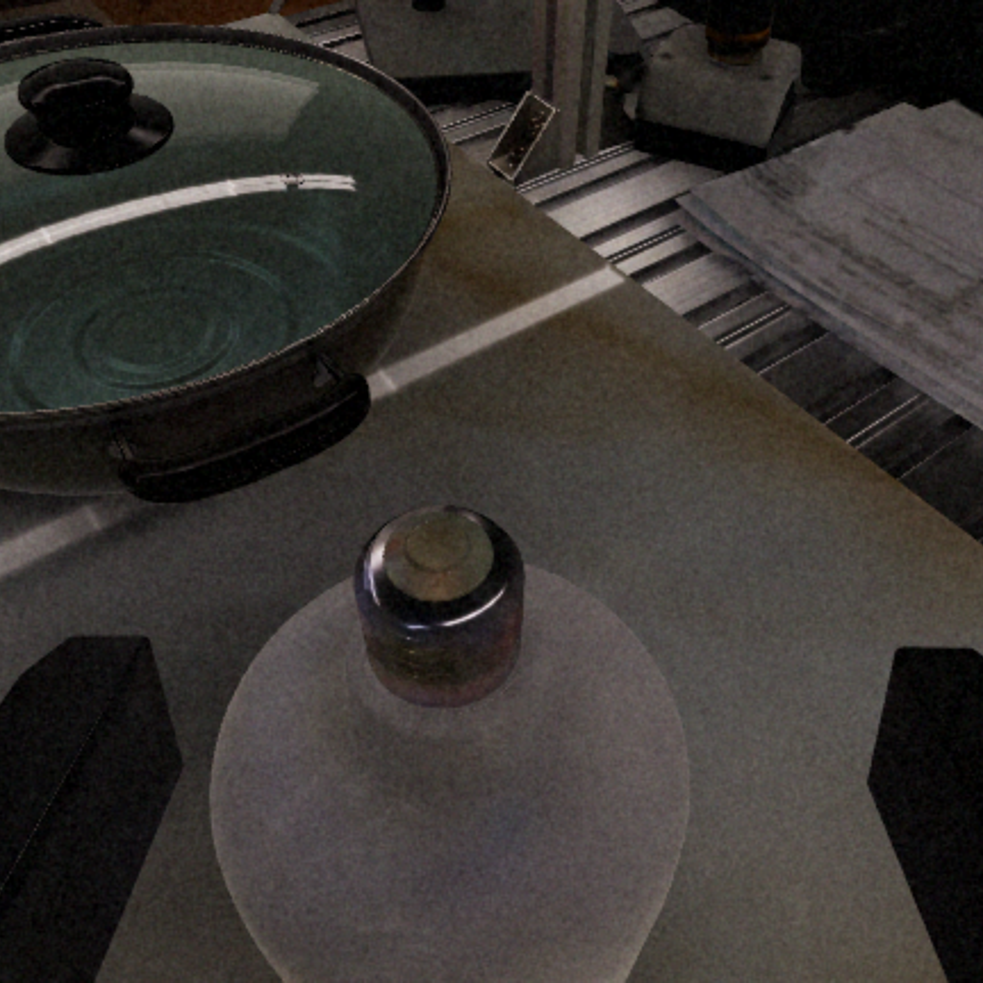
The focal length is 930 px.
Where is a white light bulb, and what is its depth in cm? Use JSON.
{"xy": [504, 763], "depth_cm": 15.8}
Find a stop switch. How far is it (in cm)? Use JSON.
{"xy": [717, 114], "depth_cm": 52.0}
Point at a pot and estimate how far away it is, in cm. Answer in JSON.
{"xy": [340, 397], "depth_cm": 29.4}
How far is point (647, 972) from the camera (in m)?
0.262
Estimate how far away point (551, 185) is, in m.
0.528
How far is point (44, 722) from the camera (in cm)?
7.2
